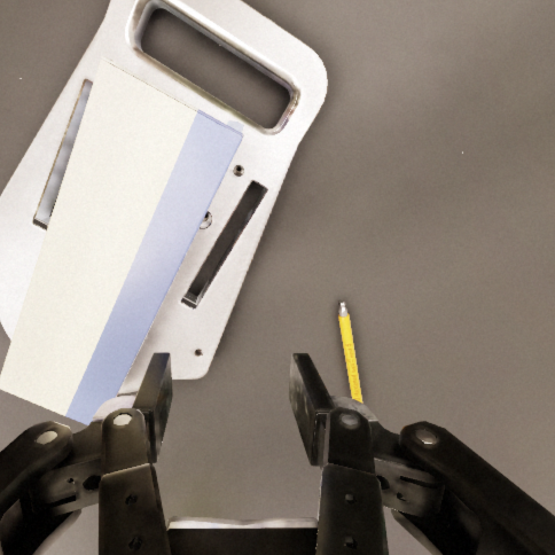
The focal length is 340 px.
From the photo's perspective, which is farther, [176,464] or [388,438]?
[176,464]

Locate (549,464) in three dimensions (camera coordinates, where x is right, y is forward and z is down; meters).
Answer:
(0.230, 0.349, 0.164)

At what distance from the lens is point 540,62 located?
0.22 meters

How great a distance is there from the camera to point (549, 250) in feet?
0.89

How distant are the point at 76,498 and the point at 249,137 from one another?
0.18 meters

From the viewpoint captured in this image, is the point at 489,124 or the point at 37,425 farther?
the point at 489,124

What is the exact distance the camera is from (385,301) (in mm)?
272

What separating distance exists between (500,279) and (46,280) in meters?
0.30

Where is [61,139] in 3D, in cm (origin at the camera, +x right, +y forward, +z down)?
(-13.2, 18.3, -8.4)

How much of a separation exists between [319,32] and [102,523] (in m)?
0.24

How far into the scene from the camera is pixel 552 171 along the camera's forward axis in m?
0.25

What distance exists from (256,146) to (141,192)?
7.6 cm

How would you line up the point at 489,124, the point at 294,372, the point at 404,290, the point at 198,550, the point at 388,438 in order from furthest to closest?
the point at 404,290 → the point at 489,124 → the point at 294,372 → the point at 388,438 → the point at 198,550

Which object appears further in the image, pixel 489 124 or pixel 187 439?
pixel 187 439

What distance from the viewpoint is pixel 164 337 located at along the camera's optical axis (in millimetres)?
239

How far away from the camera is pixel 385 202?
0.24 meters

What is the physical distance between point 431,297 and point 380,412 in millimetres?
110

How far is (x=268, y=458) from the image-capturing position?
12.57 inches

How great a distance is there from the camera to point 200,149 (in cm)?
15.6

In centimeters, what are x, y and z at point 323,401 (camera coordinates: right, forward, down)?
(1.2, 11.2, 3.9)

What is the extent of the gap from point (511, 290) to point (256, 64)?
23.8 cm

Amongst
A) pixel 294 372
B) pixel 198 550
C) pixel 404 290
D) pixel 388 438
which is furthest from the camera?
pixel 404 290

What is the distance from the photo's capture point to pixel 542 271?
0.28 m
